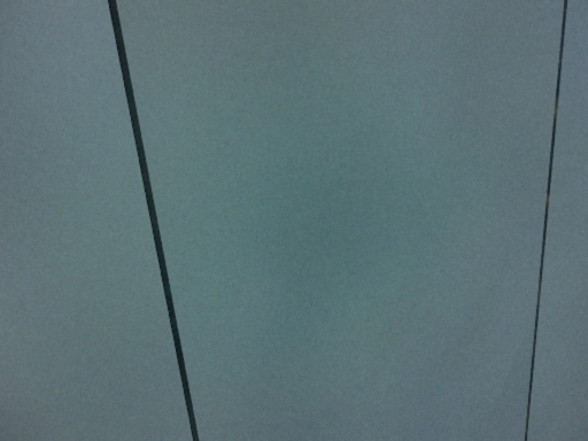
Compute the depth of the point at (320,41) in camera coordinates. Round it. Answer in a sentence.
=> The point at (320,41) sits about 43 centimeters away.
Judging by depth only, is the point at (224,170) nearer to the viewer than the point at (38,41)?
=> no
The point at (124,200) is how far from the camera? Round it. Tell me briefly.
=> Close to 39 centimeters.
Tell me the distance from the viewpoint to the point at (517,418). Round it. Tell me briefly.
=> Somewhere near 72 centimeters.
